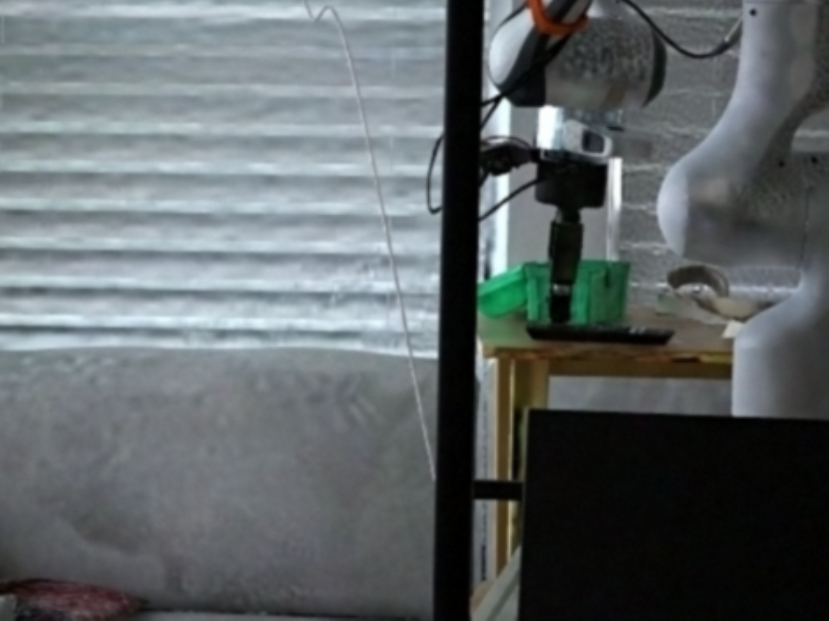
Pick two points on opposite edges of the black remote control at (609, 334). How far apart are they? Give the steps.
Physical span ~ 15.1 cm
Edges: (526, 331), (672, 337)
Apparent span = sqrt((672 - 526)**2 + (337 - 331)**2) = 146 px
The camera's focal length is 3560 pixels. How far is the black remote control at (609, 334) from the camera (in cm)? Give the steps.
Depth = focal length * physical span / apparent span = 3560 * 15.1 / 146 = 368.2 cm
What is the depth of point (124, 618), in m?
4.88
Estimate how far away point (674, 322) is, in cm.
394.0
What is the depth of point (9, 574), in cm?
505.0
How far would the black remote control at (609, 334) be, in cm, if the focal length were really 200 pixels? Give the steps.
Depth = focal length * physical span / apparent span = 200 * 15.1 / 146 = 20.7 cm
